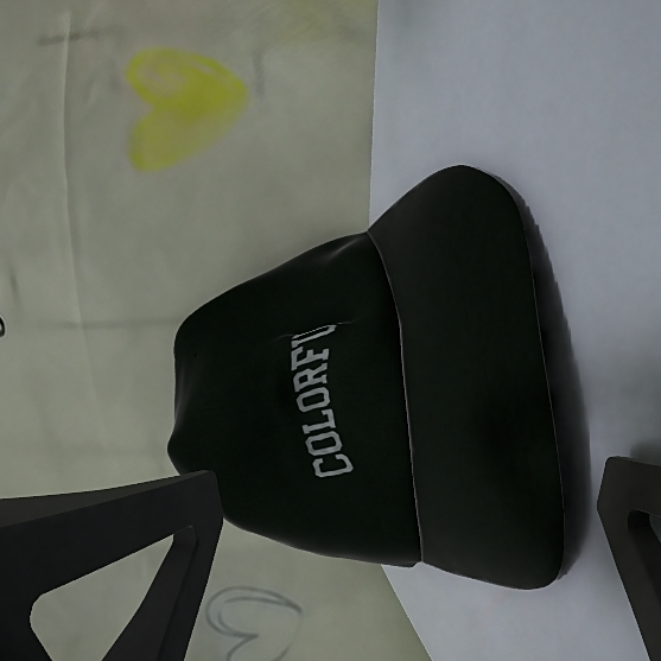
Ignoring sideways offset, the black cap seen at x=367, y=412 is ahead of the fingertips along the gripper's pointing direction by 8.8 centimeters.
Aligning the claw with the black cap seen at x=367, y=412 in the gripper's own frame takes 1.5 centimeters to the left and 1.5 centimeters down.
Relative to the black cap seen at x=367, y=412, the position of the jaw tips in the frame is lower.
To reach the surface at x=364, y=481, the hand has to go left.
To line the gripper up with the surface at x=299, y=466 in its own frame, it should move 4.5 centimeters to the left and 4.1 centimeters down.
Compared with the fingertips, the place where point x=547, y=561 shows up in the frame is lower.
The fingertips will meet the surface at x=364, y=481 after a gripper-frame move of 1.6 centimeters to the left, 4.3 centimeters down and 7.9 centimeters forward.
